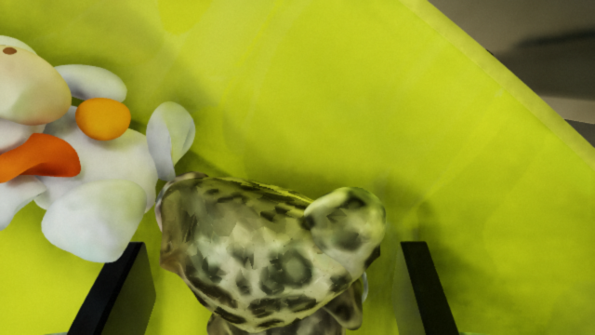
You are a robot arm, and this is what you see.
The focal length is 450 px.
### Tell me the distance from the viewpoint to the white plush bird at 68,145. Answer in a sentence.
The range from the camera to the white plush bird at 68,145 is 9.8cm.

### Along the viewing direction, how far away is the leopard plush toy at 267,275? Answer in a sentence.
The estimated depth of the leopard plush toy at 267,275 from the camera is 9.7cm.

### Report the depth value at pixel 31,194. Answer in a sentence.
In camera coordinates, pixel 31,194 has a depth of 9.5cm.

### How far away does pixel 303,166 sit from the point where this was shot? Answer in a sentence.
In this image, the depth of pixel 303,166 is roughly 12.3cm.

